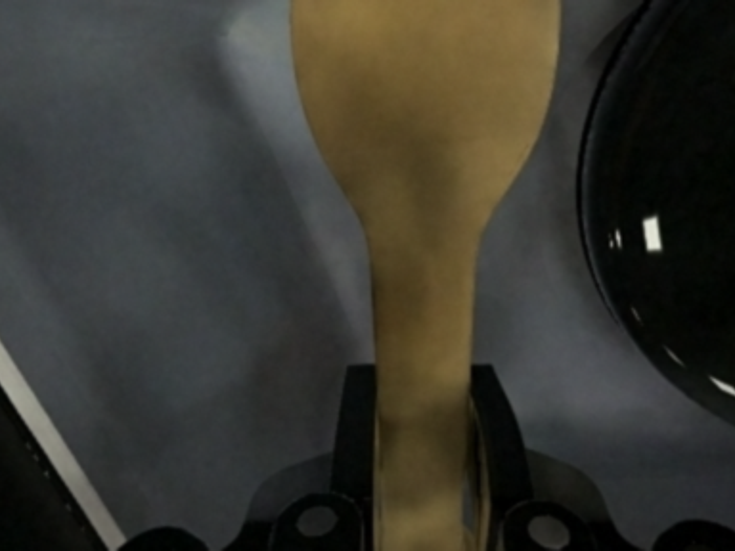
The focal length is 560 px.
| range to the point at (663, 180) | 10 centimeters |
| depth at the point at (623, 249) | 11 centimeters |
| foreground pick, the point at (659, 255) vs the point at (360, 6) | The point at (360, 6) |
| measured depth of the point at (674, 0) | 9 centimeters |
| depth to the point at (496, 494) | 8 centimeters |
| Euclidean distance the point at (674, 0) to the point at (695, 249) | 4 centimeters |
